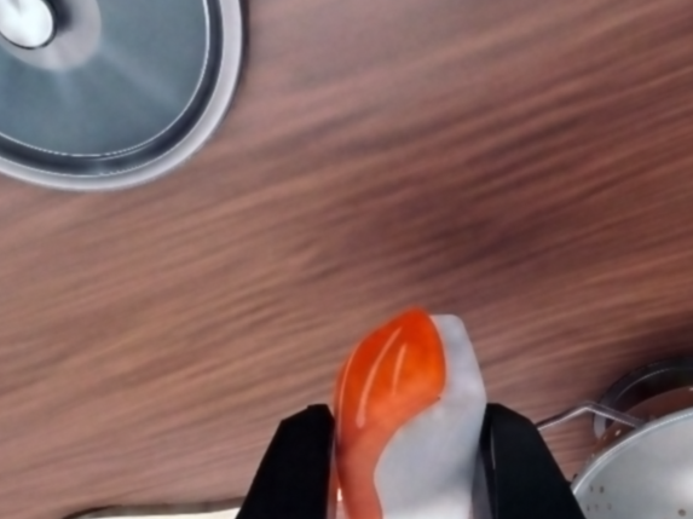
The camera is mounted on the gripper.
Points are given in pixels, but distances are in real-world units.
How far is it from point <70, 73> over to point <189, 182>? roughly 4.1 centimetres
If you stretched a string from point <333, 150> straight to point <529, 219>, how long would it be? I get 6.2 centimetres.
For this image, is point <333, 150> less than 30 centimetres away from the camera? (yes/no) yes
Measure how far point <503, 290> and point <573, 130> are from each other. I'd say 5.7 centimetres.
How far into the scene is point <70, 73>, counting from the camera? Somewhere near 15.6 centimetres.
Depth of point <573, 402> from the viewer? 22.2 centimetres, roughly.
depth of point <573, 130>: It's about 16.1 centimetres away.
